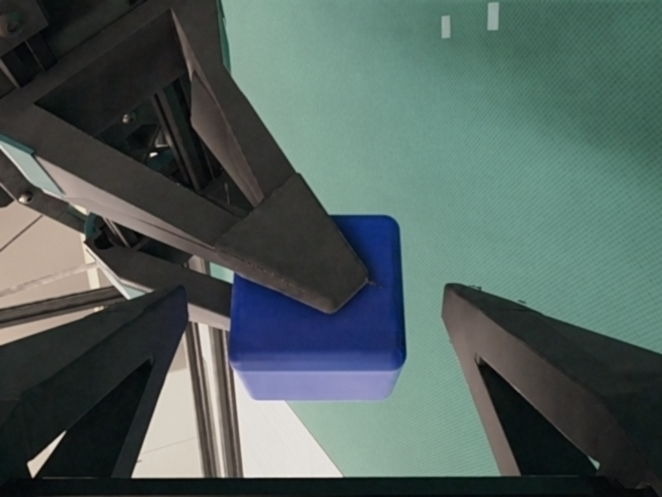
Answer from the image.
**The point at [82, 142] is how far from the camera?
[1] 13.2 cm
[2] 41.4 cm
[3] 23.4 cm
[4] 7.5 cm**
1

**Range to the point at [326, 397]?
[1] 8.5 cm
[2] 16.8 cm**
2

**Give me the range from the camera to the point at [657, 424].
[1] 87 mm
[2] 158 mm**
1

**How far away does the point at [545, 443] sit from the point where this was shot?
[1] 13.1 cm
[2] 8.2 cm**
1

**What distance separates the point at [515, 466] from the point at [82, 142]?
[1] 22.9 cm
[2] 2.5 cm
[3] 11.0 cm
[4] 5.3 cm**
3

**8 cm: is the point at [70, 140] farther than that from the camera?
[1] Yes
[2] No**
1

